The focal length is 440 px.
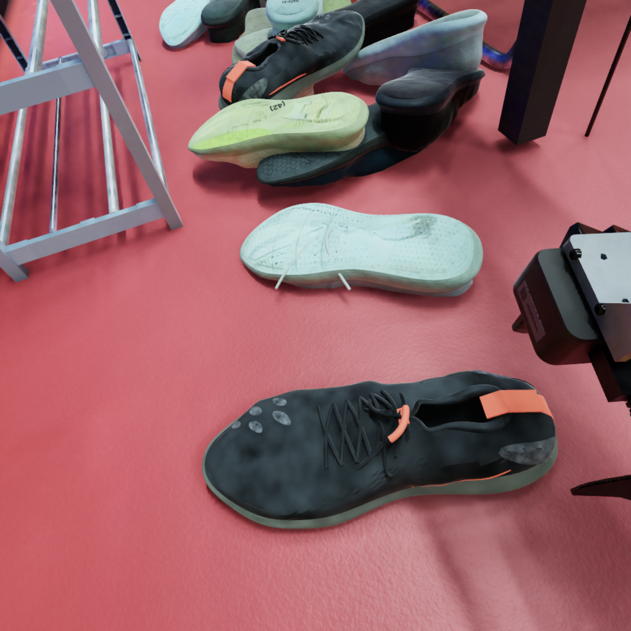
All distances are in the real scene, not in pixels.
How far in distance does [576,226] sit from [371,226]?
254 millimetres

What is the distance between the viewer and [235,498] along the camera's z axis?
0.342 m

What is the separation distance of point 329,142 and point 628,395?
1.471ft

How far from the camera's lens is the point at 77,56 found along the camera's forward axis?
886 millimetres

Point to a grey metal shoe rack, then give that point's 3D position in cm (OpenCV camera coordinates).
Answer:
(43, 84), at (-25.7, -21.8, 41.8)

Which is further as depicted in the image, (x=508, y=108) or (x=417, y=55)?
(x=417, y=55)

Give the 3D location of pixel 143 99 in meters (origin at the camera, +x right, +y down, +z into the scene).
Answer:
(-0.280, -0.352, 0.722)

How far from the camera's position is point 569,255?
0.171 metres

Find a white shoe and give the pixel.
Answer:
(354, 257)

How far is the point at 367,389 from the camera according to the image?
1.155 feet

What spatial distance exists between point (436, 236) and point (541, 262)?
0.280 meters

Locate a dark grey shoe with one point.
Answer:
(377, 153)

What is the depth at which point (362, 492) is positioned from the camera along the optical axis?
0.322 metres

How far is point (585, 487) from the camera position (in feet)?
0.756

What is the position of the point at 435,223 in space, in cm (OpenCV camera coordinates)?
(12.2, -9.3, 45.2)

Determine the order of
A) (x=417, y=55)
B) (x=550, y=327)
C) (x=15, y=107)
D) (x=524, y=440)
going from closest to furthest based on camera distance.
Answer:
(x=550, y=327) < (x=524, y=440) < (x=15, y=107) < (x=417, y=55)

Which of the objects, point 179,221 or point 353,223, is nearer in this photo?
point 353,223

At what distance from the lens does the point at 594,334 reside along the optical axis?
15.8 cm

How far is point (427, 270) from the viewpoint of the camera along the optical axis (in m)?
0.430

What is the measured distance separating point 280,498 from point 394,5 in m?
0.846

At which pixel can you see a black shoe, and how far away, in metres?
(413, 104), 0.513 metres
